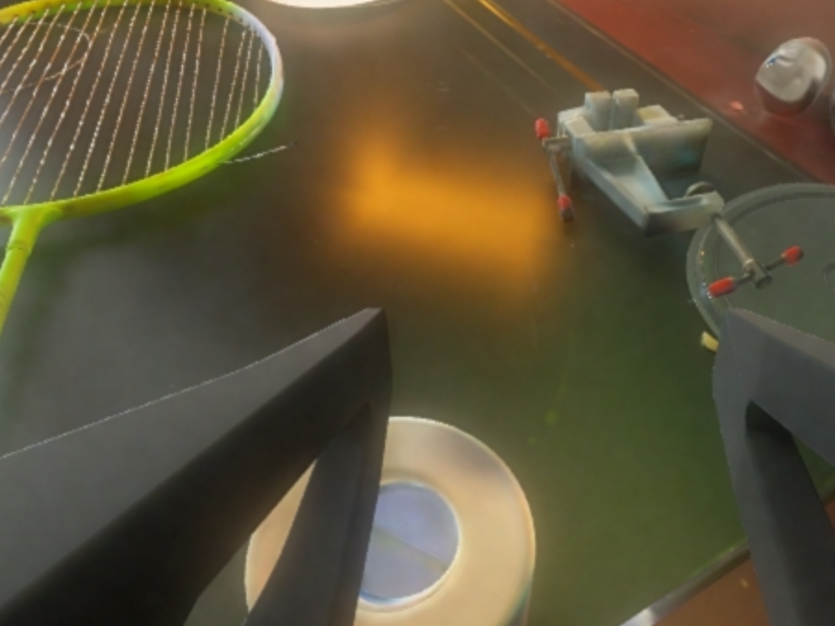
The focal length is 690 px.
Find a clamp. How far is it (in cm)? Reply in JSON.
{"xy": [652, 139], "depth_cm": 32.4}
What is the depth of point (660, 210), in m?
0.291
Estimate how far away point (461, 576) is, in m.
0.136
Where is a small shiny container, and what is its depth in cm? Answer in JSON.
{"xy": [791, 78], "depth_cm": 36.9}
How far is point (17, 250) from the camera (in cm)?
27.0
